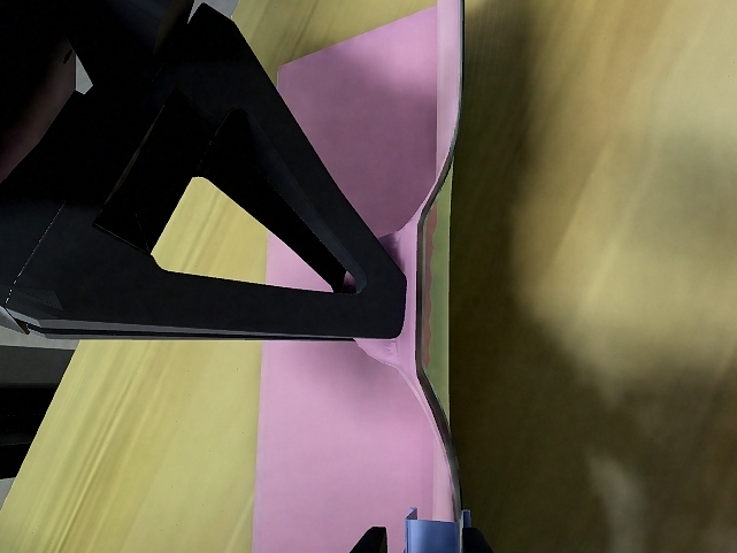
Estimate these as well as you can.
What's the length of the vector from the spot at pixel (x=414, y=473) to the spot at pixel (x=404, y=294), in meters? Roughly 0.126 m.
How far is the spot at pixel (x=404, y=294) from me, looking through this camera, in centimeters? That's 14.8 cm.
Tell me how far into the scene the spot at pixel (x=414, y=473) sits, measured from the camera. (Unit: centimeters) About 24.7 cm.
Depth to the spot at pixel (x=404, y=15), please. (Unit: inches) It's roughly 12.4 in from the lens.
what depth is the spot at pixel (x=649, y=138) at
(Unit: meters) It's about 0.243 m away.
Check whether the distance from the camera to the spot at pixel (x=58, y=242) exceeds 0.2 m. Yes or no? No.
